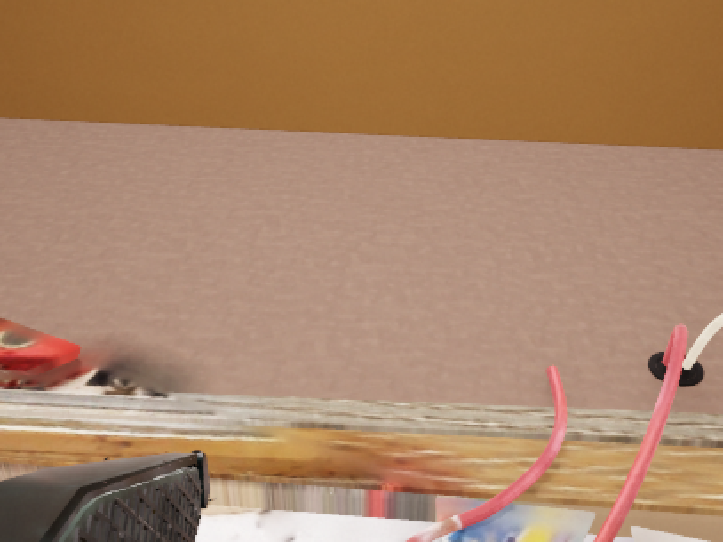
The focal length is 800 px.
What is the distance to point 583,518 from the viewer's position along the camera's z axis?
285 millimetres

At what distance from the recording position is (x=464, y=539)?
0.28 m

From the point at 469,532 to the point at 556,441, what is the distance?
5.3 centimetres

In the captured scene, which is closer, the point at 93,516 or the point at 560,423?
the point at 93,516

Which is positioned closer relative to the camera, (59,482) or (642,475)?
(59,482)

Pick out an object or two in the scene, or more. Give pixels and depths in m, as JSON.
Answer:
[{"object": "looped red cable", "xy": [627, 498], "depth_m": 0.251}]

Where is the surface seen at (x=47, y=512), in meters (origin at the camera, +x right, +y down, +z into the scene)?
(-0.018, 0.014, 0.045)

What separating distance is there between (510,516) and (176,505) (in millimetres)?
240

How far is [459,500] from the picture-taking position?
293mm

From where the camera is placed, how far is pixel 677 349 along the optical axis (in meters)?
0.29

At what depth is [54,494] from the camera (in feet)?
0.15

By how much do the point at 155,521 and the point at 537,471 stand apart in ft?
0.83

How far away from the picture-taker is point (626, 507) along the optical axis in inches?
9.82

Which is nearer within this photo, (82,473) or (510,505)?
(82,473)

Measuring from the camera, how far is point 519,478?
0.29 metres

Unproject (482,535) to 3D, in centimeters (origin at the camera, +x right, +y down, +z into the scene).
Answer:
(4.2, 9.3, 27.9)

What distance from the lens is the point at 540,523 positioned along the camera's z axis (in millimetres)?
283

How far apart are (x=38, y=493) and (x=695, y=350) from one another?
331 mm
